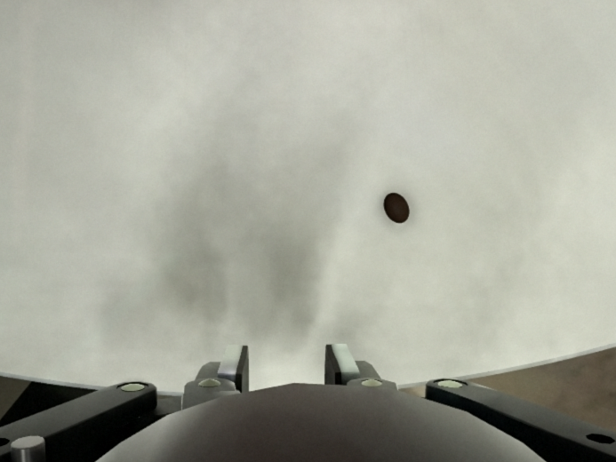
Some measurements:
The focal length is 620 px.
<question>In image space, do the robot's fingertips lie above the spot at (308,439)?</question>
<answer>Yes.</answer>
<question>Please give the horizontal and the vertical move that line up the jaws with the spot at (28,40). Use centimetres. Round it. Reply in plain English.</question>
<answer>Slide 8 centimeters to the left and 11 centimeters up.</answer>
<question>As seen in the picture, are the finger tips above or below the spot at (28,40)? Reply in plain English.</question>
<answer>The finger tips appear below the spot at (28,40) in the picture.</answer>
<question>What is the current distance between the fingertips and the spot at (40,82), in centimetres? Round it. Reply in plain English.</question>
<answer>Estimated at 12 centimeters.</answer>
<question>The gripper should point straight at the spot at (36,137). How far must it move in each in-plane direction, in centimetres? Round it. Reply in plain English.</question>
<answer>Move 8 centimeters to the left and 8 centimeters up.</answer>
